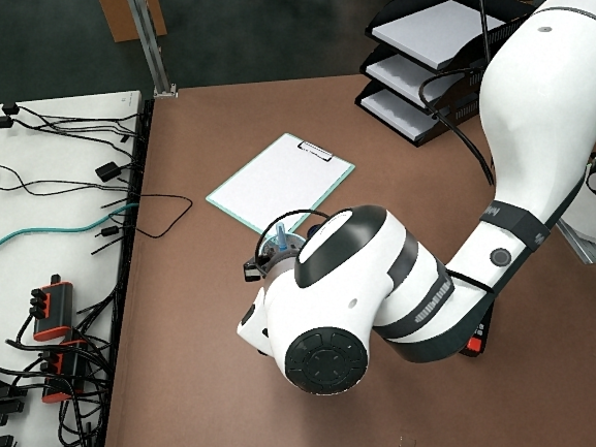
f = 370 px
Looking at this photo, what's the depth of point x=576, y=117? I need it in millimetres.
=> 308 millimeters.
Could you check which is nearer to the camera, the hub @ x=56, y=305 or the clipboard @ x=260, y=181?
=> The hub.
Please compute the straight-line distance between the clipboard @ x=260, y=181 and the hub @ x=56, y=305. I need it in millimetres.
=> 494 millimeters.
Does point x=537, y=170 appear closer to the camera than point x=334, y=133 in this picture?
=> Yes.
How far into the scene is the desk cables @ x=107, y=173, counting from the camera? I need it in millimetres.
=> 916 millimeters.
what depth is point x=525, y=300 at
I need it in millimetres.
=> 721 millimeters.
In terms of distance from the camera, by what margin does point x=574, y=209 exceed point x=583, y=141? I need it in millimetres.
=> 479 millimeters.
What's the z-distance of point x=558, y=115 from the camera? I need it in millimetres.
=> 308 millimeters.
